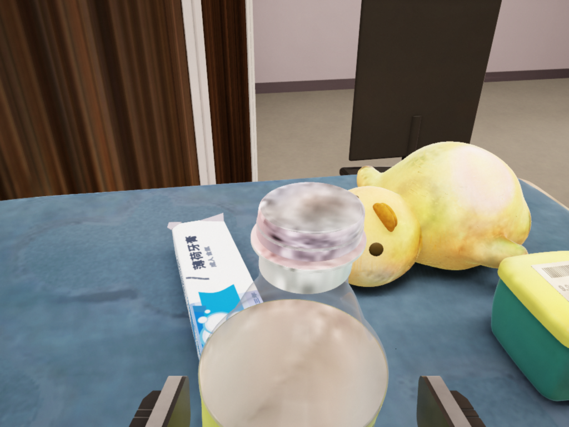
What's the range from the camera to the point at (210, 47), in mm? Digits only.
1128
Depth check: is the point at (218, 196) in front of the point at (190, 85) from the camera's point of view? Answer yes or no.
Yes
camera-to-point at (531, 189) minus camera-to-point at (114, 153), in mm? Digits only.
-410
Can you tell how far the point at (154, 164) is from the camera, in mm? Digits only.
1088
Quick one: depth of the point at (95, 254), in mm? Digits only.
461
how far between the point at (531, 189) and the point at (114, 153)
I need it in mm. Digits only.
807
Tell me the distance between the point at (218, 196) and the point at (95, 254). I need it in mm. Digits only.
164
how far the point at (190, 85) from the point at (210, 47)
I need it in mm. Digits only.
120
